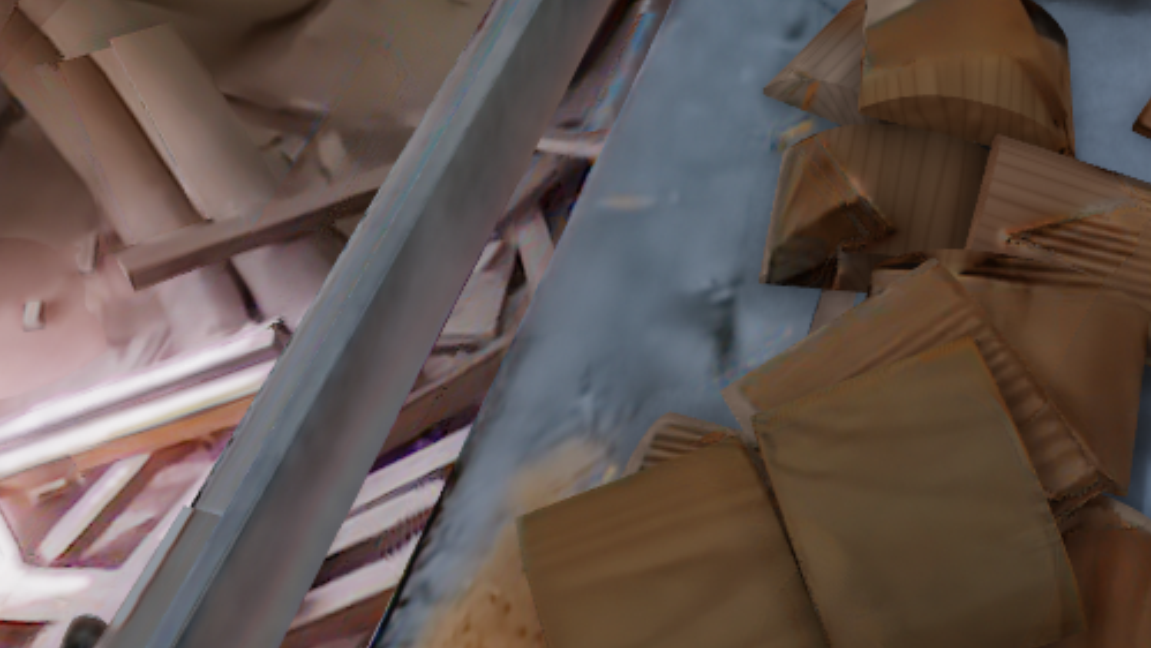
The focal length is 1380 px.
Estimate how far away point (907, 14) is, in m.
0.763
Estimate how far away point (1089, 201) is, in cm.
67.3
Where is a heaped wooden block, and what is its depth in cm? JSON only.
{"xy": [942, 79], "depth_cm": 72.7}
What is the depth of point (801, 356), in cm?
60.0
